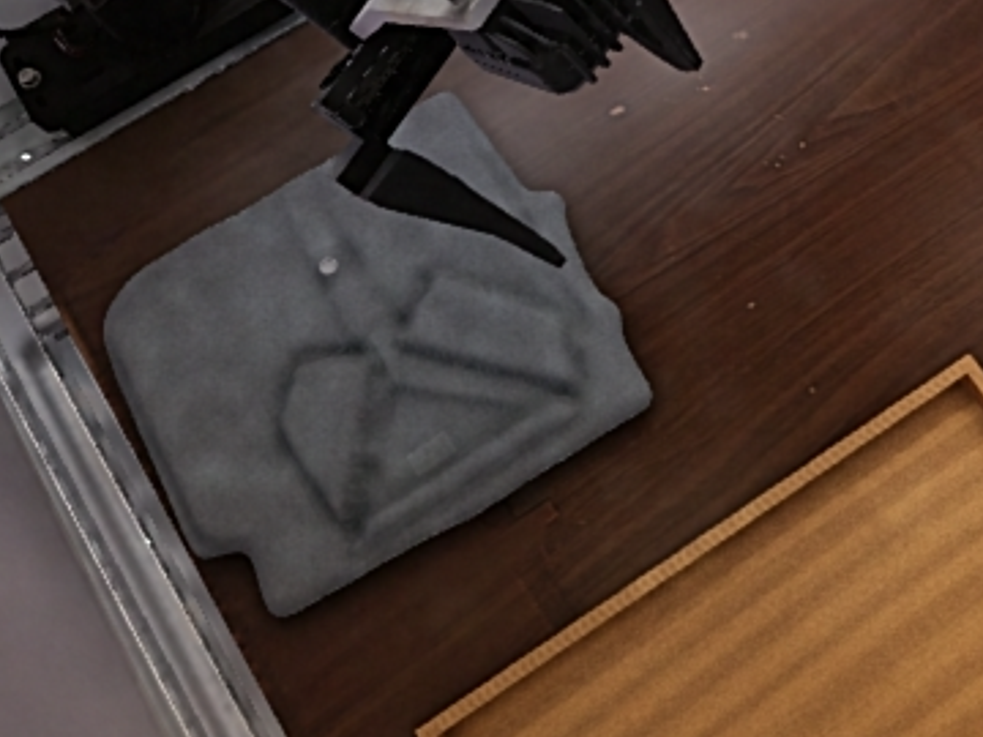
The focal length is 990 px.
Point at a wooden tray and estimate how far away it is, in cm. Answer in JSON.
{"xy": [547, 653], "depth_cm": 52.8}
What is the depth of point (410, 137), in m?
0.630
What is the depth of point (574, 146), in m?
0.653
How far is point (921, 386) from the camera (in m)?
0.598
